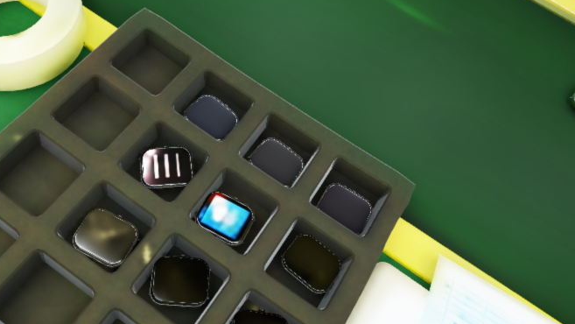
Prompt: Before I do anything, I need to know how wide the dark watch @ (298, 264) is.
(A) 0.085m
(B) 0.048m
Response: (B) 0.048m

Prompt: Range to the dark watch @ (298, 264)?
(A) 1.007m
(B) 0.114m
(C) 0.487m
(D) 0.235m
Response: (C) 0.487m

